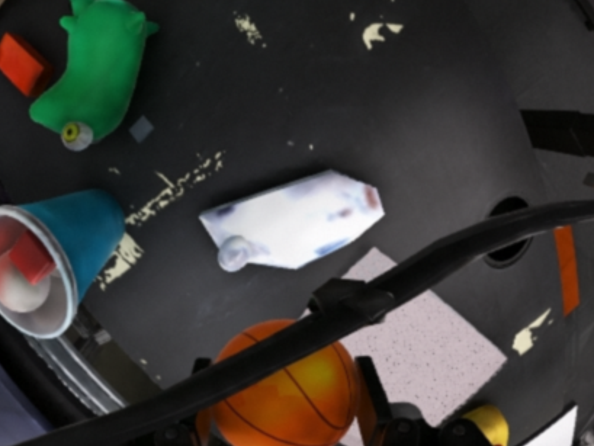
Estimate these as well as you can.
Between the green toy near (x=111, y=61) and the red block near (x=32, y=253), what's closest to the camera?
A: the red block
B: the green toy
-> A
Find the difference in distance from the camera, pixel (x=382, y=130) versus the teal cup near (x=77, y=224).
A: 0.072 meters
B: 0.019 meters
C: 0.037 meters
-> A
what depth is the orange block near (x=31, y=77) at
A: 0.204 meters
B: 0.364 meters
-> A
